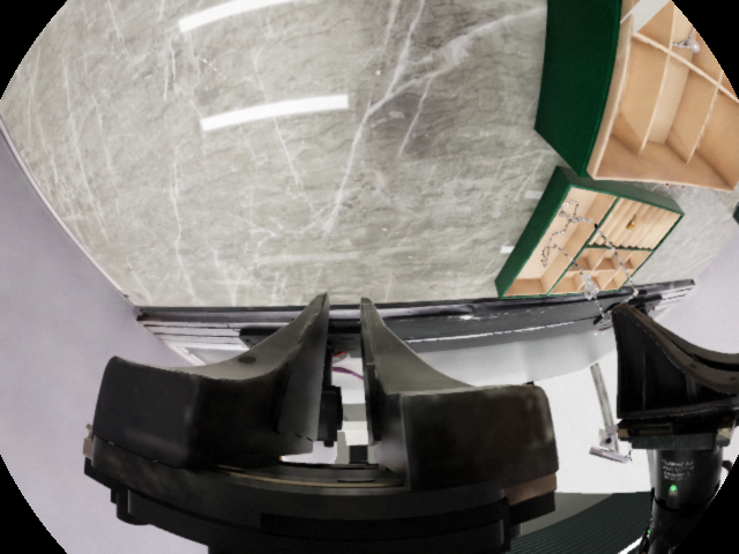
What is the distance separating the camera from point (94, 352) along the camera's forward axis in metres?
0.247

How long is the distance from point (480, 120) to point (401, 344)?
150mm

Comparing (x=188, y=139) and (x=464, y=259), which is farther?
(x=464, y=259)

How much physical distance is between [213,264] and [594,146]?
319 mm

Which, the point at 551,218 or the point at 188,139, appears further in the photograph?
the point at 551,218

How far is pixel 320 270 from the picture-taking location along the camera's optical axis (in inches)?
10.71

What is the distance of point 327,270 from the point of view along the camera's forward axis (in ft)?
0.894

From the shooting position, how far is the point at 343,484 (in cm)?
3.0

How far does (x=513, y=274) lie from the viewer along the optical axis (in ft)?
0.831

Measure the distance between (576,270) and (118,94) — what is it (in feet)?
1.437

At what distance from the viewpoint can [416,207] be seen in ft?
0.696

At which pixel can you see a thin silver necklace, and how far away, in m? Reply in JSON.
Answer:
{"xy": [592, 293], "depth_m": 0.171}

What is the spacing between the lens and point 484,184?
0.194 meters

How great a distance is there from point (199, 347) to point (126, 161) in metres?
0.366

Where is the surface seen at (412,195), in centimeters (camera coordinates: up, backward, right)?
(6.1, -20.3, 3.2)

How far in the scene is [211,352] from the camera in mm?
439

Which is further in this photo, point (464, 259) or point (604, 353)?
point (604, 353)

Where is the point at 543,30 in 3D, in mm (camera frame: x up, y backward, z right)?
(142, -96, 100)
